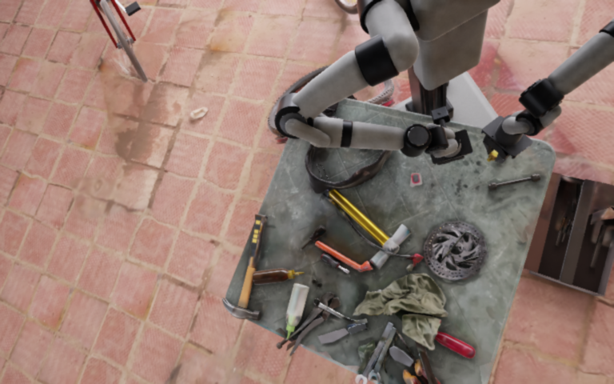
the brake disc at (448, 242) depth from viewpoint - 111.2 cm
direct distance the gold bike pump at (367, 224)–the white squeeze bottle at (301, 295) - 28.6 cm
camera-to-green rag at (412, 307) distance - 104.0 cm
distance from camera to the spot at pixel (470, 348) - 101.0 cm
camera range to the orange tube at (335, 254) - 119.8 cm
